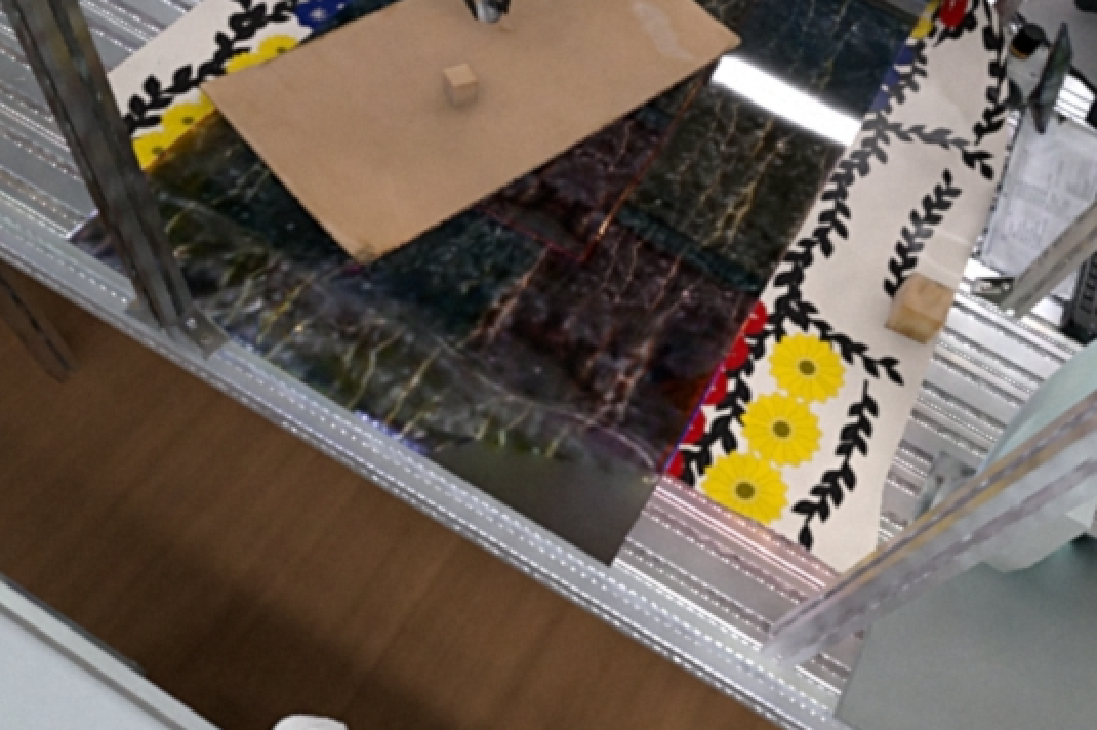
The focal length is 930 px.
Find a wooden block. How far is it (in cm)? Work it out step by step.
Position in the image: (931, 302)
Endpoints: (907, 337), (932, 281)
Span in the image = sqrt((932 - 907)^2 + (337 - 281)^2) = 61 px
Actual span ≈ 6.7 cm
Distance = focal length * actual span / span in the image = 930 * 6.7 / 61 = 102.1 cm
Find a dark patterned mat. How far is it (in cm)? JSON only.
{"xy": [454, 325], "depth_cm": 92.5}
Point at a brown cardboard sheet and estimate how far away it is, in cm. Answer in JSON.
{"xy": [361, 177], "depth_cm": 98.5}
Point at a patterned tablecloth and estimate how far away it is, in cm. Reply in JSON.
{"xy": [769, 454], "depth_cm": 91.9}
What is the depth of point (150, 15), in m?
1.057
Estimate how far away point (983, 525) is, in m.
0.526
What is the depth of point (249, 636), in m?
1.423
